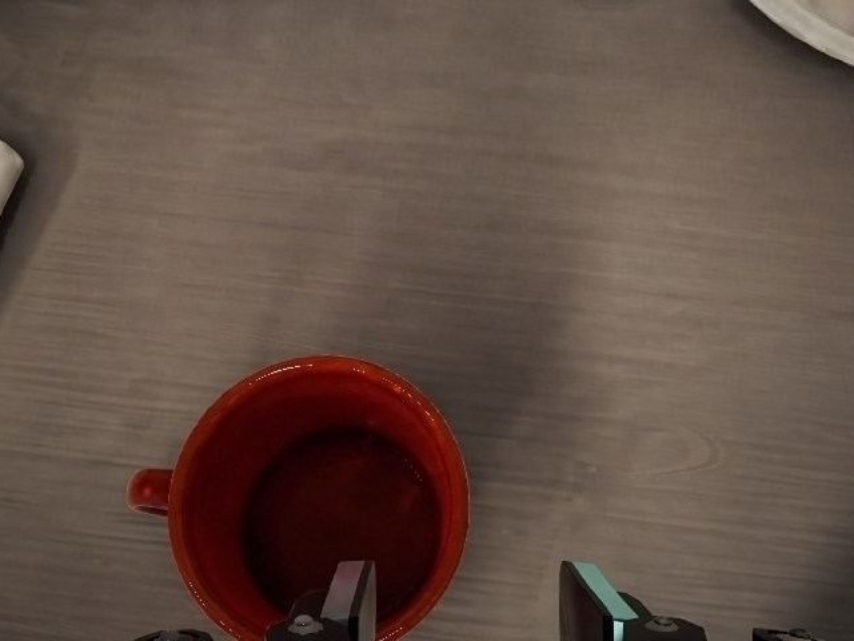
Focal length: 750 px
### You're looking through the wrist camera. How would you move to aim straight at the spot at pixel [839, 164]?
Right by 191 mm, up by 141 mm

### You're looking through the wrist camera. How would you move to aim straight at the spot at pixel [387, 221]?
Left by 25 mm, up by 112 mm

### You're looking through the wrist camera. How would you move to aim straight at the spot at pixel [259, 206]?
Left by 85 mm, up by 119 mm

